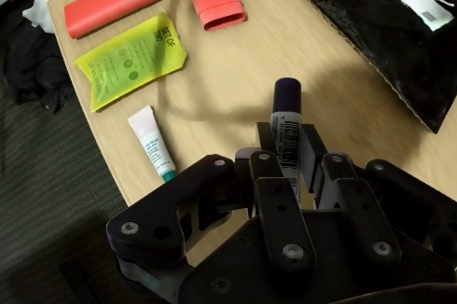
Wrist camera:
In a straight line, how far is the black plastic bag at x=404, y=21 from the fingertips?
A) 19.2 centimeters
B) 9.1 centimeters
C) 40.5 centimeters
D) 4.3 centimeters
A)
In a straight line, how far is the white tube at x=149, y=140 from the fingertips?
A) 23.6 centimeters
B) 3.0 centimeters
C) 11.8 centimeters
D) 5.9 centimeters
C)
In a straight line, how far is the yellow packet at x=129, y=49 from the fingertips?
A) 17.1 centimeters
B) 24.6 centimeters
A)
